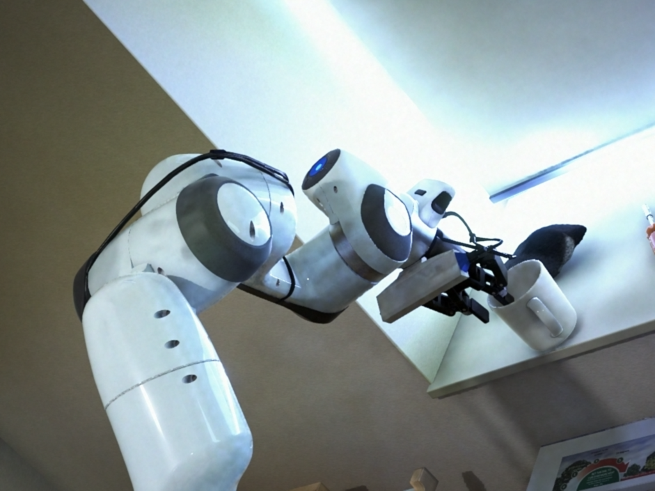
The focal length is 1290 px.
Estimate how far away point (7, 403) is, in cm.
238.6
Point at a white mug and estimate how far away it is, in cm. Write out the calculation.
Location: (531, 322)
Edge pixels: (511, 329), (556, 284)
Span in the image = √((556 − 511)² + (329 − 284)²) = 64 px
Real span ≈ 8.6 cm
Depth = focal length × real span ÷ span in the image = 1290 × 8.6 ÷ 64 = 173.3 cm
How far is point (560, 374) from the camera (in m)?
1.81
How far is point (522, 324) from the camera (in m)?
1.74
